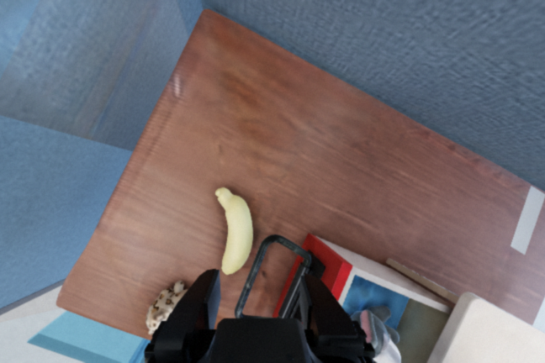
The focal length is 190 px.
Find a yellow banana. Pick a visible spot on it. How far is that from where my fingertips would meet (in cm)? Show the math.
Where the fingertips would meet: pixel (259, 282), depth ≈ 13.1 cm
Yellow banana: pixel (232, 263), depth ≈ 21.4 cm
Forward = object depth − fingertip depth = 21.4 − 13.1 = 8.3 cm
Right of the fingertips ≈ -2.9 cm
Down from the fingertips ≈ 2.2 cm
Total distance = √(forward² + right² + down²) = √(8.3² + (-2.9)² + 2.2²) = 9.1 cm
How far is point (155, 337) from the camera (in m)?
0.088
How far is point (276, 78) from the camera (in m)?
0.242
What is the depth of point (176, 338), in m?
0.081
